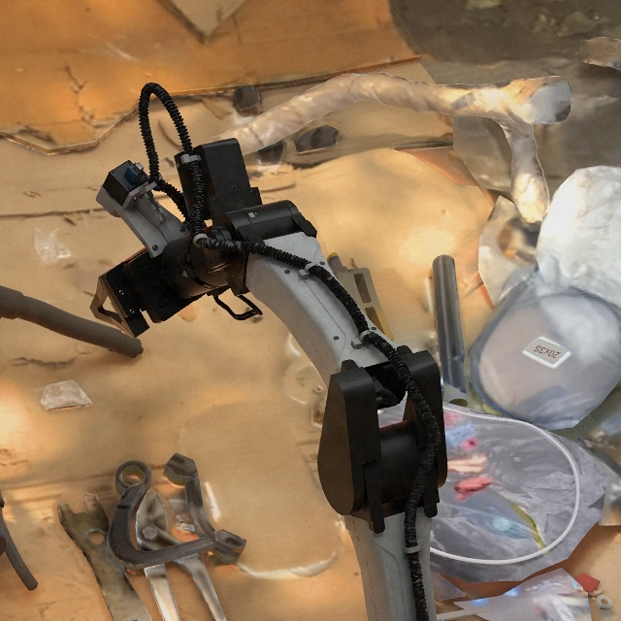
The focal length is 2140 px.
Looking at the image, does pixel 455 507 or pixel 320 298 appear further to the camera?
pixel 455 507

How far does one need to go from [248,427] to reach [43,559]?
281mm

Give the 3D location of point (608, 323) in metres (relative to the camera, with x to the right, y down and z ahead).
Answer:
(0.332, 0.015, 2.381)

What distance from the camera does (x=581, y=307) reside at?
241.1cm

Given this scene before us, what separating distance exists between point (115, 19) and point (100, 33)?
0.116 feet

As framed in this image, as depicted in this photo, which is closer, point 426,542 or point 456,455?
point 426,542

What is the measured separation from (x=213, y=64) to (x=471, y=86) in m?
0.338

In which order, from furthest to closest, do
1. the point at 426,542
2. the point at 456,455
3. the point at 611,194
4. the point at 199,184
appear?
the point at 611,194 > the point at 456,455 > the point at 199,184 > the point at 426,542

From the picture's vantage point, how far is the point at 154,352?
2.280 m

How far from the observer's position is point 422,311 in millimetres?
2399

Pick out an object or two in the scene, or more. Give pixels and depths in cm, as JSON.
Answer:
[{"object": "black handlebar", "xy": [113, 340], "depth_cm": 222.8}, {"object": "grey spanner", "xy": [117, 588], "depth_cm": 205.3}, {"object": "dark grey curved bracket", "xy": [121, 545], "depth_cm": 207.2}, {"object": "translucent grey round bag", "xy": [554, 381], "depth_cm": 230.8}]

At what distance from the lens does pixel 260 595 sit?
208.4cm

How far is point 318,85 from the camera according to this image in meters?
2.526

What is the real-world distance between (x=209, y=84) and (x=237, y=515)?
0.654 metres

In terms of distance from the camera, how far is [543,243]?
245.9 centimetres

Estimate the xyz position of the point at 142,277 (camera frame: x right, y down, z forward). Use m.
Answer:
(-0.158, -0.031, 2.014)

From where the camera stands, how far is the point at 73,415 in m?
2.198

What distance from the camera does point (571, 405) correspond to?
2285 mm
